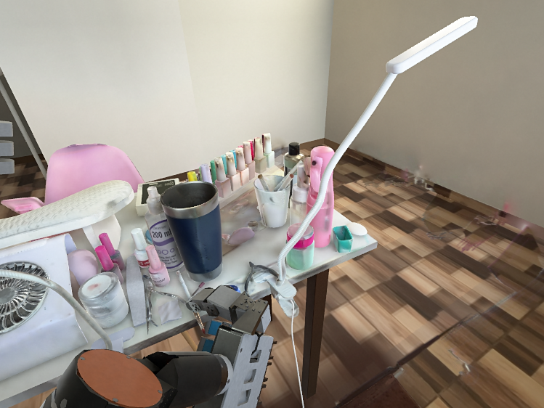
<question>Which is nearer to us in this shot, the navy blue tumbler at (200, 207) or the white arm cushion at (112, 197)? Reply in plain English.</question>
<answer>It looks like the navy blue tumbler is nearer.</answer>
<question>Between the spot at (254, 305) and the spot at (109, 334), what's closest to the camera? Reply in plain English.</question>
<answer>The spot at (254, 305), it seems.</answer>
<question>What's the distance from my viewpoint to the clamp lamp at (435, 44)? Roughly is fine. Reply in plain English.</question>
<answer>About 39 cm from the camera.</answer>
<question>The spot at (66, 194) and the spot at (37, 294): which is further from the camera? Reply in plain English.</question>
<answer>The spot at (66, 194).</answer>
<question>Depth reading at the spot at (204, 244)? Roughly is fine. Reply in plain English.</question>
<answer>I'd say 46 cm.</answer>
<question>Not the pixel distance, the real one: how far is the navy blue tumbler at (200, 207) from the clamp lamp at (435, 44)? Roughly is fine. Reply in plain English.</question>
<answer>I'd say 41 cm.</answer>
